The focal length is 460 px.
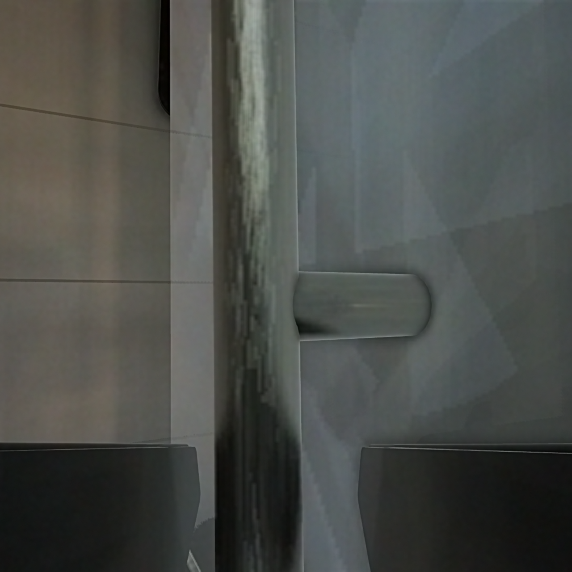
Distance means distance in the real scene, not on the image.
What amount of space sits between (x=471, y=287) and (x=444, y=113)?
27mm

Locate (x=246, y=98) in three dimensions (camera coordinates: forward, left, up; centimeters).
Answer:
(6.1, 0.5, 2.5)

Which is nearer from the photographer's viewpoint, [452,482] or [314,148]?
[452,482]

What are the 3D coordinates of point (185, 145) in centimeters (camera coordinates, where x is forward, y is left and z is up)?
(22.6, 4.9, 6.9)

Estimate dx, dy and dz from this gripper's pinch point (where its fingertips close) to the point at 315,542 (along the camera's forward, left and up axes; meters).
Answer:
(0.026, -0.008, -0.027)

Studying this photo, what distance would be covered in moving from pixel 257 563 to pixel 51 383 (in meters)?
0.535

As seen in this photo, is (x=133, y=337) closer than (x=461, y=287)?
No

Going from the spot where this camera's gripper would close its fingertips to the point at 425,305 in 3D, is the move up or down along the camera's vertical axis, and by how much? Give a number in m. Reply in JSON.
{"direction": "up", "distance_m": 0.029}

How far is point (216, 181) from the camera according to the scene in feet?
0.207

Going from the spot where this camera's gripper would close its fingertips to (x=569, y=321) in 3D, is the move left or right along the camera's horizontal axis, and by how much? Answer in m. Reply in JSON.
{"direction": "right", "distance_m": 0.034}

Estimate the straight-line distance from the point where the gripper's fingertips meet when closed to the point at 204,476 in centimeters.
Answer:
12.4

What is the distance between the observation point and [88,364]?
1.761 ft

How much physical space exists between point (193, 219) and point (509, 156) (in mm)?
168

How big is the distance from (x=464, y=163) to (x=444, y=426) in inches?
1.56

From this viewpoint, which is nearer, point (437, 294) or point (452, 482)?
point (452, 482)

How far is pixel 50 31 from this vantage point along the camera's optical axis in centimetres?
53.9

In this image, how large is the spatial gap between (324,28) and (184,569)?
11.0 centimetres

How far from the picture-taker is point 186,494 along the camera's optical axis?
0.070 metres

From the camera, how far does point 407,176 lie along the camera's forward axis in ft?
0.256

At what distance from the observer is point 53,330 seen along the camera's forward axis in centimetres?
52.3

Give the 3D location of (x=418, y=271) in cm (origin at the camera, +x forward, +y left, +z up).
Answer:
(7.6, -2.2, 0.2)

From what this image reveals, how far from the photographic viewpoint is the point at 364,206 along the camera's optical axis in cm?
8.9

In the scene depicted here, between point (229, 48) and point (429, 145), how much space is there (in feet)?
0.112

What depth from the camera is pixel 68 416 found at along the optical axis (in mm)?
524

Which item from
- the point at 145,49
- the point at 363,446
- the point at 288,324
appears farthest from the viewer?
the point at 145,49

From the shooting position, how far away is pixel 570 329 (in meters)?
0.053

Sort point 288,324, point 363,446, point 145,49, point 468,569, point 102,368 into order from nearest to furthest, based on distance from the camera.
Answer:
point 468,569 → point 288,324 → point 363,446 → point 102,368 → point 145,49
